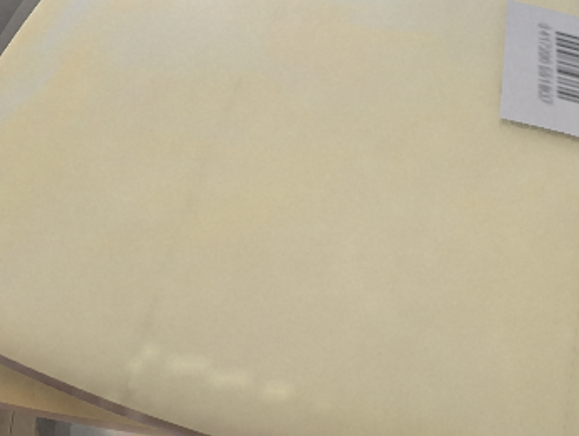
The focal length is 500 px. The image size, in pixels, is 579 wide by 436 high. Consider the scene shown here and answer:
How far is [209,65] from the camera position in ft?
0.40

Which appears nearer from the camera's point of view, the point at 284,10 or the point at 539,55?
the point at 539,55

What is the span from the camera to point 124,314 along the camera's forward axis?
0.10m

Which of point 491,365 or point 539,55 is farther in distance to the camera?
point 539,55

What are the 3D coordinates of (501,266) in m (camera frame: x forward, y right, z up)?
(0.086, 0.039, -0.008)

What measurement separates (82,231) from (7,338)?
0.03 meters

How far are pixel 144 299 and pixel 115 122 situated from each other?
1.92 inches

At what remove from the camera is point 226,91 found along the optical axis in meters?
0.12

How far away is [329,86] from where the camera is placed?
0.366 ft

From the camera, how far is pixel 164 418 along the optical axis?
87 millimetres

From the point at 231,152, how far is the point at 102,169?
33 mm

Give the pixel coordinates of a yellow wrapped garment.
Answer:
[284, 139]

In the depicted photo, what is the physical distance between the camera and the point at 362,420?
79 mm

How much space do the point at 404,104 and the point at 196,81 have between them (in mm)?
51

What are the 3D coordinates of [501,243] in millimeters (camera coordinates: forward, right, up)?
(88, 39, -4)

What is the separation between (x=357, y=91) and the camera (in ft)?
0.36

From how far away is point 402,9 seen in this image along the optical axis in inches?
4.72
